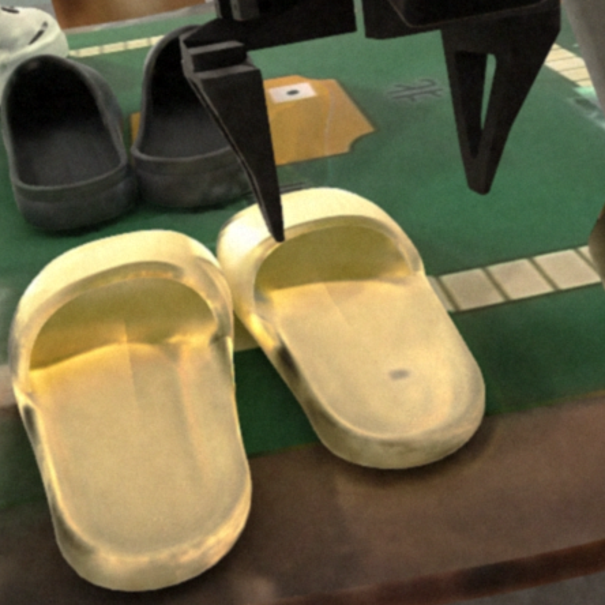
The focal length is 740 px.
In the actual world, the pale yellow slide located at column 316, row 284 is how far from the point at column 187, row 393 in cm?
Approx. 11.3 centimetres
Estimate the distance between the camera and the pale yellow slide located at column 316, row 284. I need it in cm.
Approx. 44.6 centimetres
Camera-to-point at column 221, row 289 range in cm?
Approx. 40.0 centimetres
